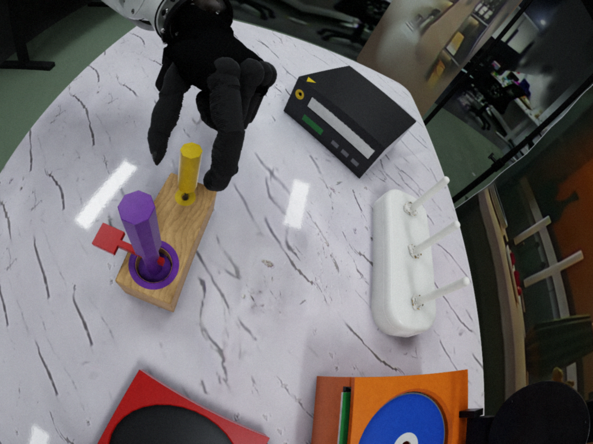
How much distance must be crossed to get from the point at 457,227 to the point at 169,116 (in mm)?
322

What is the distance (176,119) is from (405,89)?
777 mm

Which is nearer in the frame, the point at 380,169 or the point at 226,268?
the point at 226,268

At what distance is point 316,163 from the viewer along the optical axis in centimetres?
41.8

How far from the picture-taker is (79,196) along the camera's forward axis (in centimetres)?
25.5

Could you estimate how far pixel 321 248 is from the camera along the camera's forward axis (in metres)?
0.346

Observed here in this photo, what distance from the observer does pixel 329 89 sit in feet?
1.327

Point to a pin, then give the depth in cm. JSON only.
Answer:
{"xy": [187, 183], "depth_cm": 23.1}

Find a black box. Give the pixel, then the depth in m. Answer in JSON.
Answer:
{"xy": [340, 111], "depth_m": 0.385}

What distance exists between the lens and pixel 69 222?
237 mm

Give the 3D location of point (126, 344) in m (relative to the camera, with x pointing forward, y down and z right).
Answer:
(0.210, 0.119, -0.165)

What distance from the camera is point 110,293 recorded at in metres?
0.226

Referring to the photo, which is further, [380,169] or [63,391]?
[380,169]

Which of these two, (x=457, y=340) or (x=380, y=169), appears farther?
(x=380, y=169)

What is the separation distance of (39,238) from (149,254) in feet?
0.629

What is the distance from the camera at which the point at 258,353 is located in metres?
0.256

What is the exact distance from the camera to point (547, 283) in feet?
1.481

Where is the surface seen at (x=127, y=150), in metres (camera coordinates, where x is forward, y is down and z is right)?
(0.308, -0.096, -0.228)

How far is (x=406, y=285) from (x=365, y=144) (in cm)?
21.4
